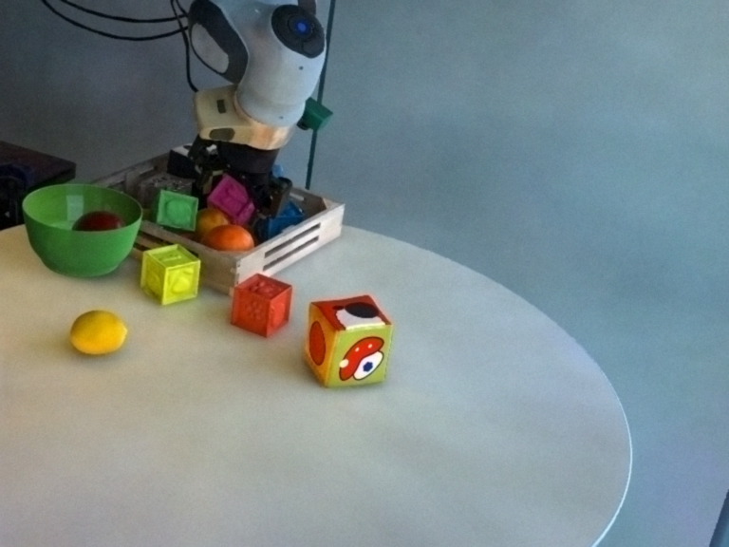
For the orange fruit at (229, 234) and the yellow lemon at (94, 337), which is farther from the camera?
the orange fruit

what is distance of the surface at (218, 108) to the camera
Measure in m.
1.41 m

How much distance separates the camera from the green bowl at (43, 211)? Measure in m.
1.52 m

